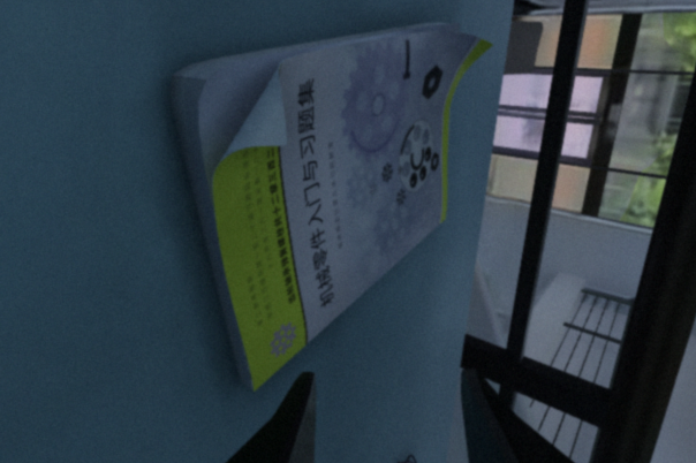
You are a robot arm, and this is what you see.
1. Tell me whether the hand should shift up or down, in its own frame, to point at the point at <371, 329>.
down
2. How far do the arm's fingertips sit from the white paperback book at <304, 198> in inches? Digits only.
5.6
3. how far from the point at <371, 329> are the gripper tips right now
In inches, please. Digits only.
10.1
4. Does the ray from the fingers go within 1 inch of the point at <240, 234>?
no
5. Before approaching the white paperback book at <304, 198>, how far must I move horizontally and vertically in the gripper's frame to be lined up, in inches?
left by 1.8, up by 2.2
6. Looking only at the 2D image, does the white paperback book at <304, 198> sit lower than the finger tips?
no
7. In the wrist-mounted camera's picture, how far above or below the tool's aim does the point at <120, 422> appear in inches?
down by 1.7
